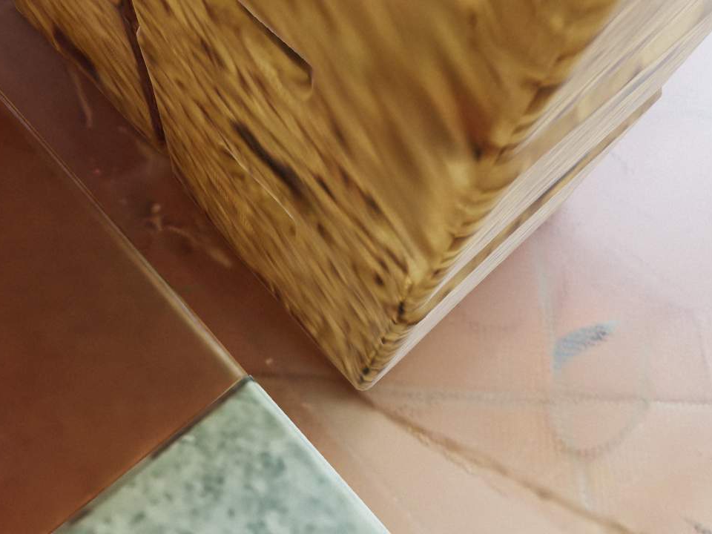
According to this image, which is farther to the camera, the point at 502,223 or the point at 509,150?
the point at 502,223

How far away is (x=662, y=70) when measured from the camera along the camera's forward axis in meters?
0.358

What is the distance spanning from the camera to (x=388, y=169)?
0.871ft

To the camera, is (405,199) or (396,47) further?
(405,199)

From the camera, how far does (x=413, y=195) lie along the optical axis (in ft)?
0.860

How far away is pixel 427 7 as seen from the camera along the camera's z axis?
0.643 ft

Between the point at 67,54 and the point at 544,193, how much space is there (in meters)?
0.503

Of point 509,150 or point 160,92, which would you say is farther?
point 160,92

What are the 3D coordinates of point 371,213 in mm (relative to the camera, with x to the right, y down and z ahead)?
(8, -28, 303)

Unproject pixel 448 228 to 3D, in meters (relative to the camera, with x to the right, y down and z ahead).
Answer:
(0.042, -0.017, 0.258)

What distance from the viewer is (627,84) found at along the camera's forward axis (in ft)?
0.921

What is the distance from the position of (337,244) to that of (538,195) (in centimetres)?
13.7

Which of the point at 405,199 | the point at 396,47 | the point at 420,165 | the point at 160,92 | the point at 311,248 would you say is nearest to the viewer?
the point at 396,47

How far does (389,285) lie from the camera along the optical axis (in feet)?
1.094

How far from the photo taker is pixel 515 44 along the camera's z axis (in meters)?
0.177

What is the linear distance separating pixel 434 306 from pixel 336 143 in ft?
0.388

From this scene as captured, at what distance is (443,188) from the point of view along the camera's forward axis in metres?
0.241

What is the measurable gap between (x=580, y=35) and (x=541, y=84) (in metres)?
0.019

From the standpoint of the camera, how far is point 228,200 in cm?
46.0

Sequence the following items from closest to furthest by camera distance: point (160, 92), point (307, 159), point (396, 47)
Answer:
point (396, 47)
point (307, 159)
point (160, 92)

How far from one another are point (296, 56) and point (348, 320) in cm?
19.0

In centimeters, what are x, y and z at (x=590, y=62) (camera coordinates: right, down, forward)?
(8.0, -7.0, 19.4)

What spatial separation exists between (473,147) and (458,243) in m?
0.060
